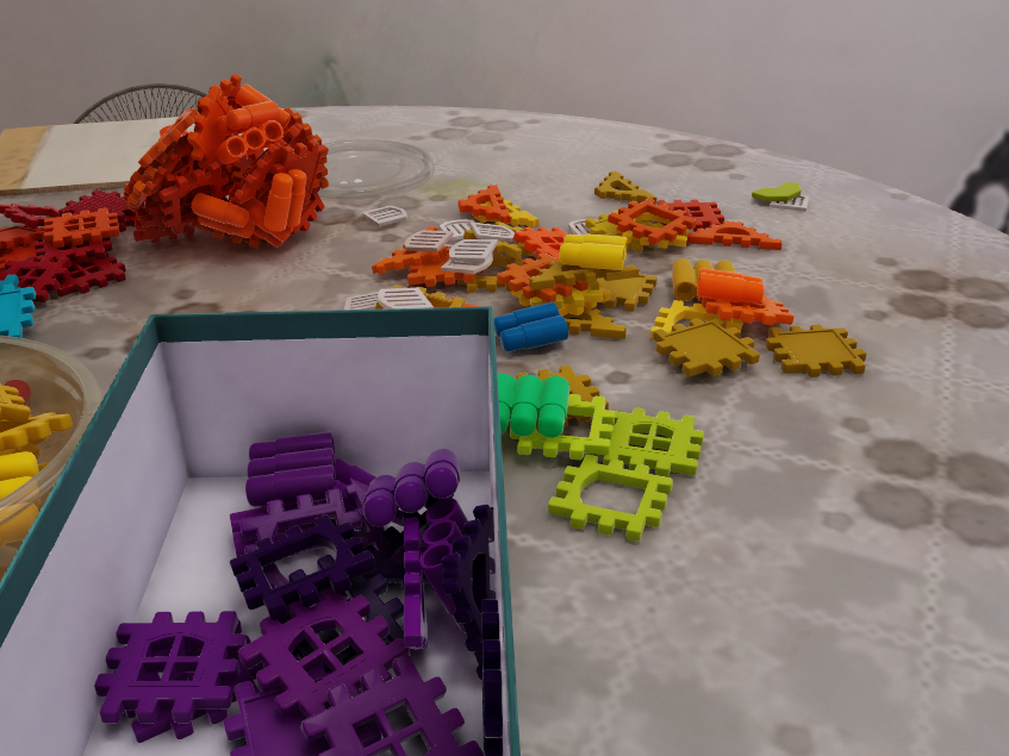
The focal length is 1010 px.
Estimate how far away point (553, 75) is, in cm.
203.1
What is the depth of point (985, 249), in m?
0.765
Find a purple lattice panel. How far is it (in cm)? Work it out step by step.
Location: (194, 632)
Edge pixels: (107, 667), (239, 667)
Size in the image = 239 - 107 = 132 px
Real size ~ 5.6 cm
Depth = focal length * real size / size in the image = 1010 * 5.6 / 132 = 42.8 cm
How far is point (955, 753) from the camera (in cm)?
38.0
